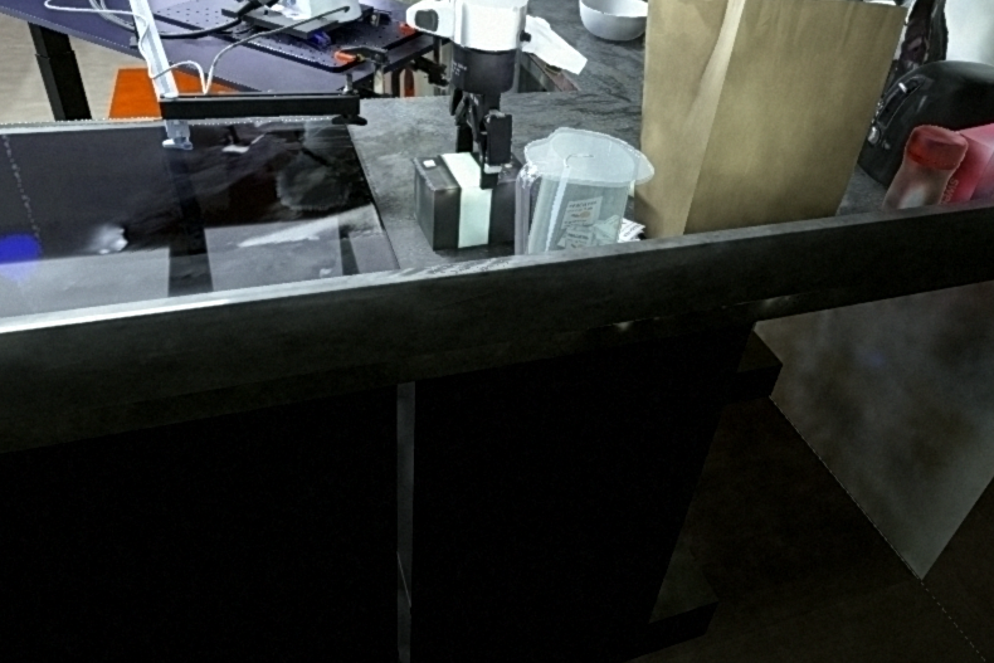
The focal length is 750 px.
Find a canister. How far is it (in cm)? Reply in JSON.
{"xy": [934, 145], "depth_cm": 96.3}
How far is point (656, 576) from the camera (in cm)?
126.6
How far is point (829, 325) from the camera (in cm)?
181.8
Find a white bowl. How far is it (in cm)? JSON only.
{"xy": [622, 23], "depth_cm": 163.6}
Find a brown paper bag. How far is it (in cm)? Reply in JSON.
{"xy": [715, 68], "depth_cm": 88.9}
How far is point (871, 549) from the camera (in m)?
1.69
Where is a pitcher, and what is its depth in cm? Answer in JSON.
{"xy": [566, 165], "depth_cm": 76.8}
